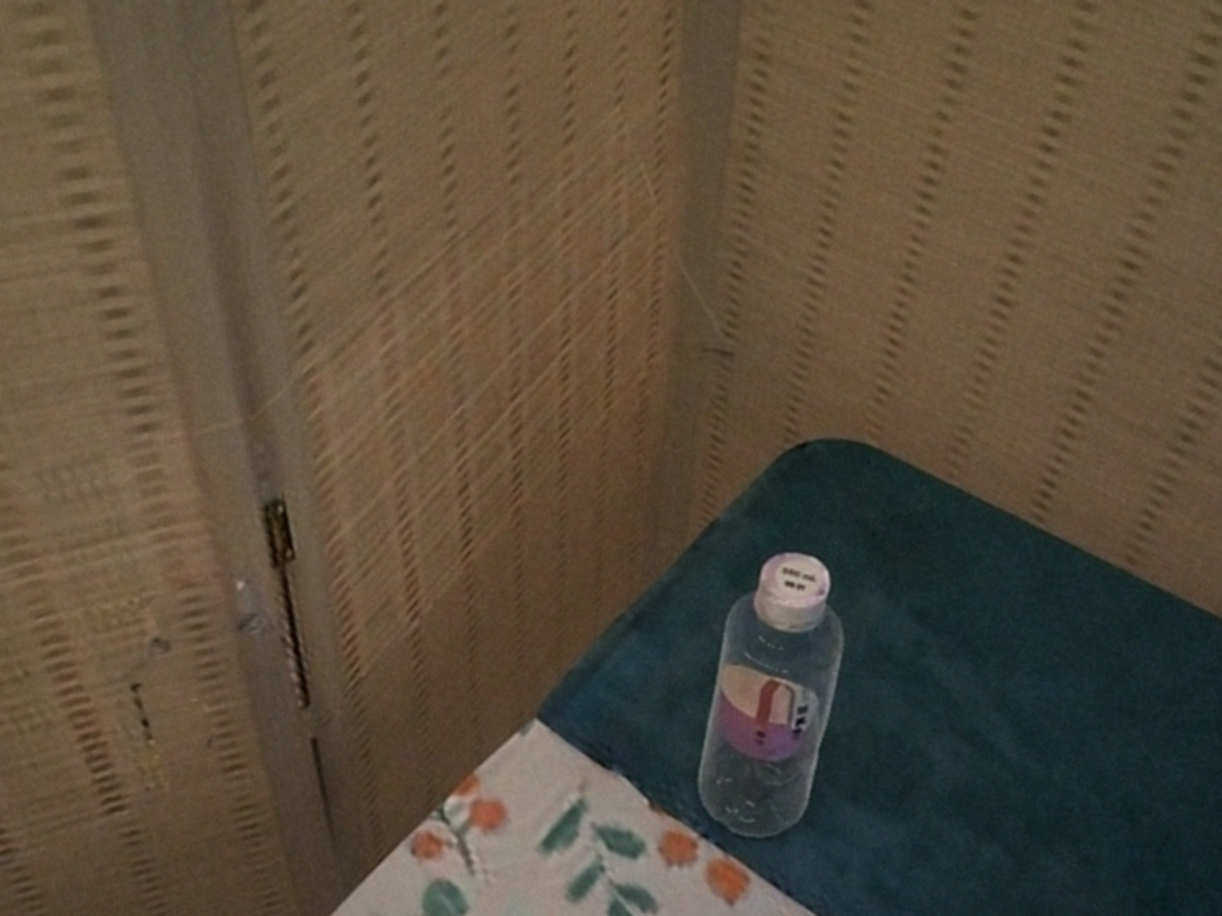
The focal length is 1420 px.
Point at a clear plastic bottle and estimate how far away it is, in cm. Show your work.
Location: (762, 797)
Edge pixels: (711, 706), (825, 726)
Apparent span = √((825 - 711)² + (726 - 706)²) = 116 px
Physical span ≈ 5.4 cm
Distance from the camera = focal length × physical span / apparent span = 1420 × 5.4 / 116 = 66.1 cm
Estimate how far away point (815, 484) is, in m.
0.92
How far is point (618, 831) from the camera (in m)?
0.73
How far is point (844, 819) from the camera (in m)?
0.74
